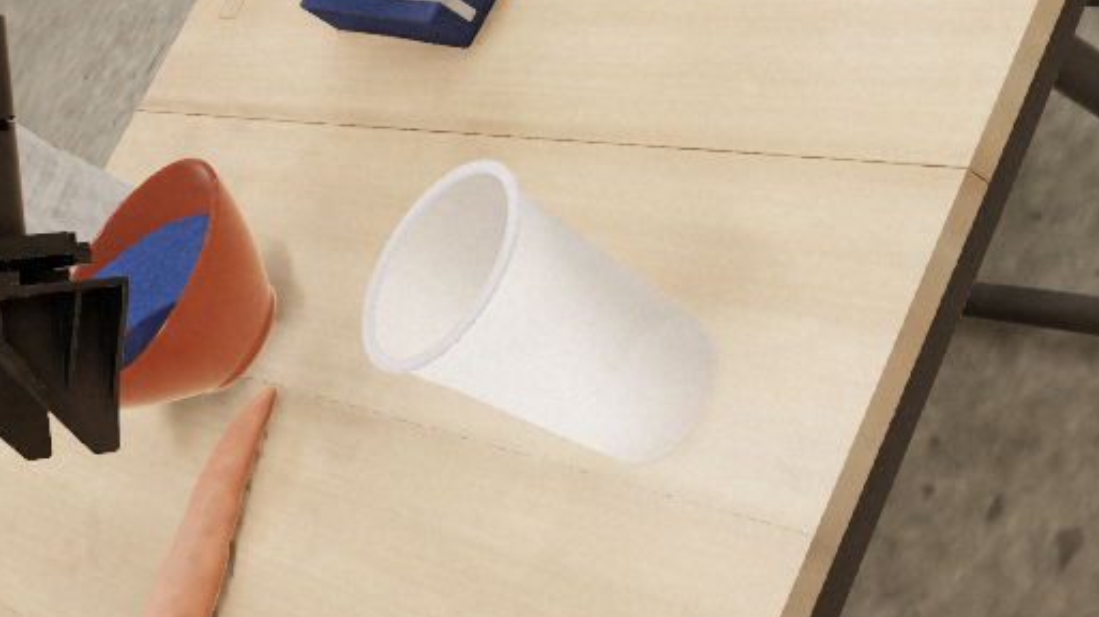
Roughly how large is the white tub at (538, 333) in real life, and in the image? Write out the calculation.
Real span ~ 14.1 cm
Edges: (394, 229), (672, 449)
Span in the image = sqrt((672 - 394)**2 + (449 - 229)**2) = 355 px
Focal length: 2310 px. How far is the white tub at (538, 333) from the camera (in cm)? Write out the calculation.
Distance from the camera = focal length * real span / span in the image = 2310 * 14.1 / 355 = 91.7 cm
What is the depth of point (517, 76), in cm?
117.1
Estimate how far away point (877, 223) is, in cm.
90.8
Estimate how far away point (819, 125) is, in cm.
96.9
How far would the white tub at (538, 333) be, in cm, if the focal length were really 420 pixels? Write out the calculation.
Distance from the camera = focal length * real span / span in the image = 420 * 14.1 / 355 = 16.7 cm
